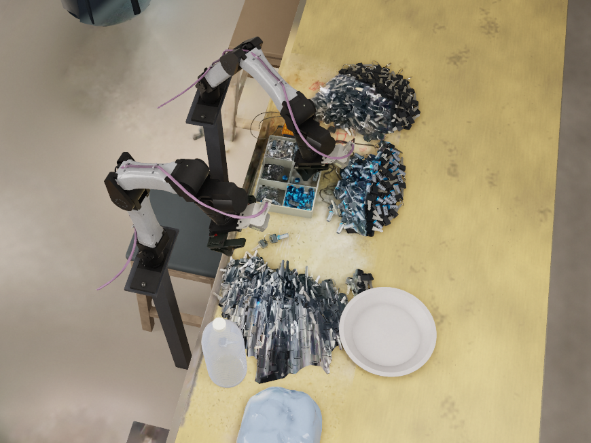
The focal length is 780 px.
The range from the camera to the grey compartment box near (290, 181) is 2.40m.
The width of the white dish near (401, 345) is 0.26m.
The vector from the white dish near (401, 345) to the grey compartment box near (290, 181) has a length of 0.61m.
